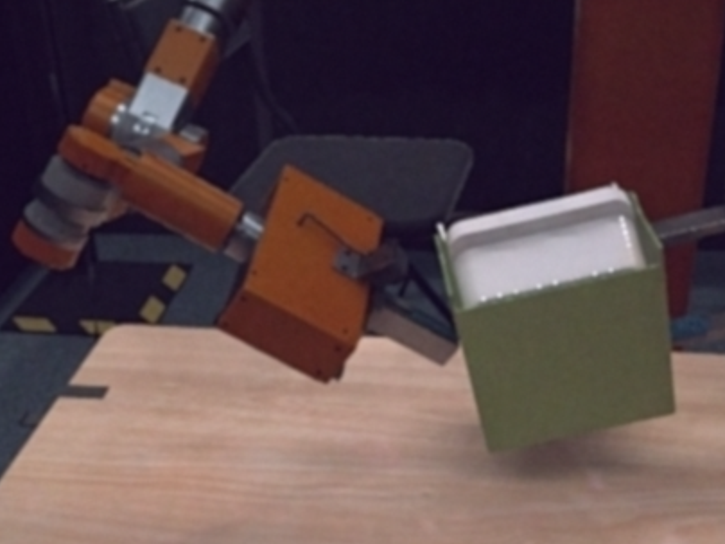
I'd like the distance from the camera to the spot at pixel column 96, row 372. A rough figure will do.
0.99 meters
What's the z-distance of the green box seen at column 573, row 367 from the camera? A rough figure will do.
0.75 meters
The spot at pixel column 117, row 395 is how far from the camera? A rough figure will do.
0.96 meters
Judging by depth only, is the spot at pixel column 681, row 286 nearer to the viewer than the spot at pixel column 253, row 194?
yes
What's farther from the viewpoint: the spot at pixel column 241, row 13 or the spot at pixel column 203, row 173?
the spot at pixel column 203, row 173
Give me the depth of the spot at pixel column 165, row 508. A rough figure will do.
0.81 meters
